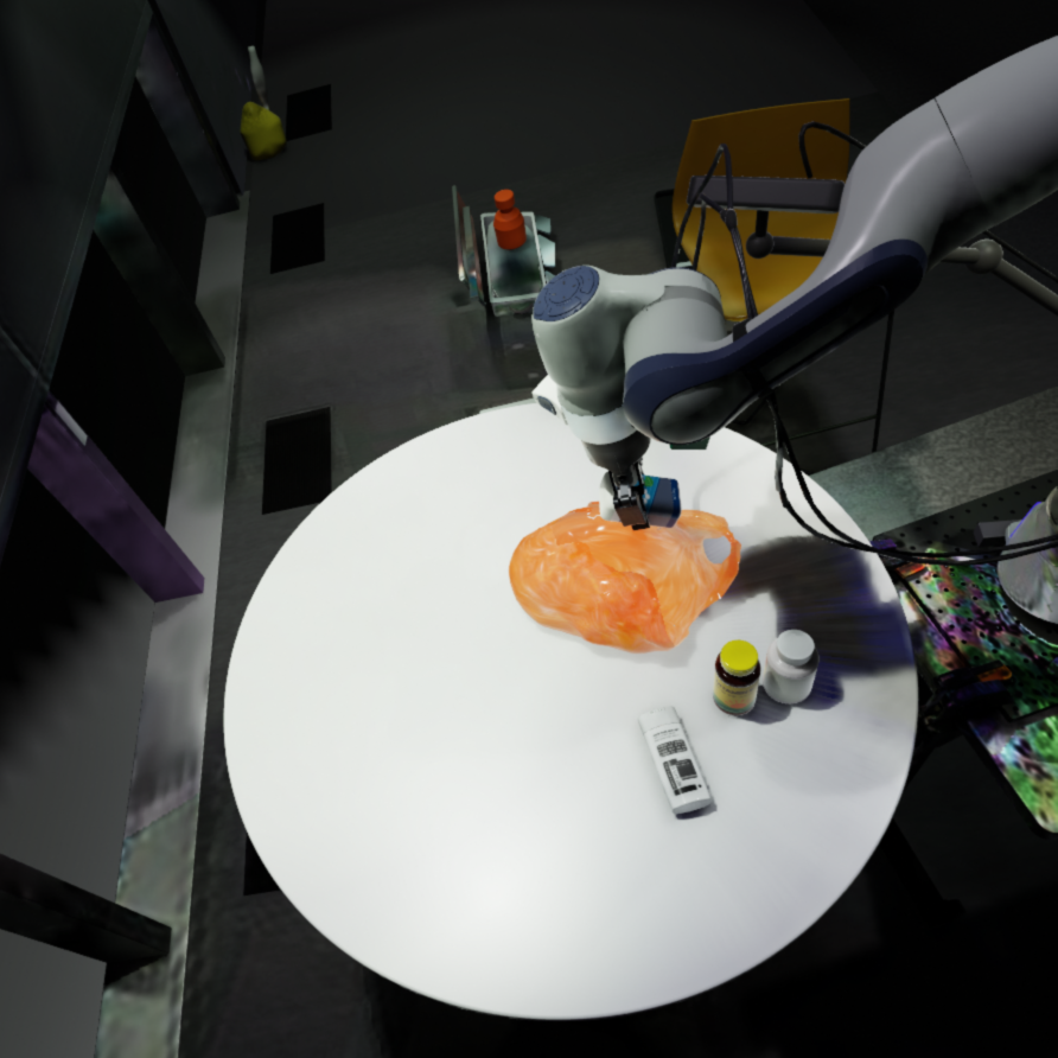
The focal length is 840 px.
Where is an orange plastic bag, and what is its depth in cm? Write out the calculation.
Location: (630, 599)
Edge pixels: (508, 567), (728, 587)
Size in pixels = sqrt((728 - 508)^2 + (587 - 567)^2) = 221 px
Actual size: about 28.8 cm
Distance = focal length * actual size / size in pixels = 840 * 28.8 / 221 = 109.5 cm
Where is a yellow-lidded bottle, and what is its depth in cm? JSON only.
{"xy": [737, 701], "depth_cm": 98.1}
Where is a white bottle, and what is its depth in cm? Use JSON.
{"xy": [794, 681], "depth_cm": 96.1}
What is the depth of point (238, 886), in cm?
207.7
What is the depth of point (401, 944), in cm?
93.4
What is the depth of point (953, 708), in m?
1.068
